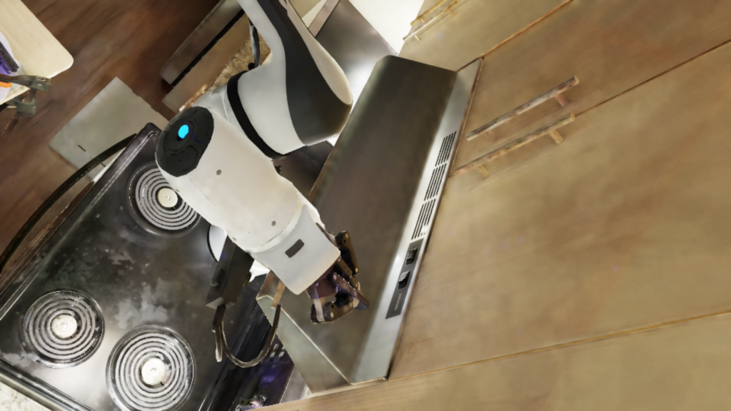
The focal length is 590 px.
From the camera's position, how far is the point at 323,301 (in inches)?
27.24

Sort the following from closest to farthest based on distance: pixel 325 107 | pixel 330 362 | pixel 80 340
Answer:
pixel 325 107
pixel 330 362
pixel 80 340

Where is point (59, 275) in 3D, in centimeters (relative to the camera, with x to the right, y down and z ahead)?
(-72.1, 16.6, 138.2)

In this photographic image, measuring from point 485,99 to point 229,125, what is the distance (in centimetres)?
65.9

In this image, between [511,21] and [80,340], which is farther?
[80,340]

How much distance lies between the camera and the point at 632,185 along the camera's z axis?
654 mm

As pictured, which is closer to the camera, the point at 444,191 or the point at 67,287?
the point at 444,191

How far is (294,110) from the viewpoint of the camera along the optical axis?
57.6 centimetres

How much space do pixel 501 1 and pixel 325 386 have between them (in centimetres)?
99.0

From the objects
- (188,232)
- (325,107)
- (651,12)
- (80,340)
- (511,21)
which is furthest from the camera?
(188,232)

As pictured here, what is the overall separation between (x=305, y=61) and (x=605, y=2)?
0.67m

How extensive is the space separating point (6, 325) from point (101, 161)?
1.699ft

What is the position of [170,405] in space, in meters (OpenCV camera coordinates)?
(-0.478, 0.492, 1.440)

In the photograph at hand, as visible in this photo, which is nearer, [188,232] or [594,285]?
[594,285]

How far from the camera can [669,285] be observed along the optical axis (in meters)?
0.53

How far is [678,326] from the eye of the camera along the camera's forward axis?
497 millimetres

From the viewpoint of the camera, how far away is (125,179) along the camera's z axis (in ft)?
5.17

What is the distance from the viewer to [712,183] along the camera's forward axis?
0.57 m

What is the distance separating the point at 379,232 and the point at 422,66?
457 mm

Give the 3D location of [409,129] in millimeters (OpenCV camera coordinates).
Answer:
(83, -144, 1110)

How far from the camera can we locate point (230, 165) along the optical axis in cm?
53.4

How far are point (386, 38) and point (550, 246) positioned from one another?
5.507ft

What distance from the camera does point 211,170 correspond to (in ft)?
1.72
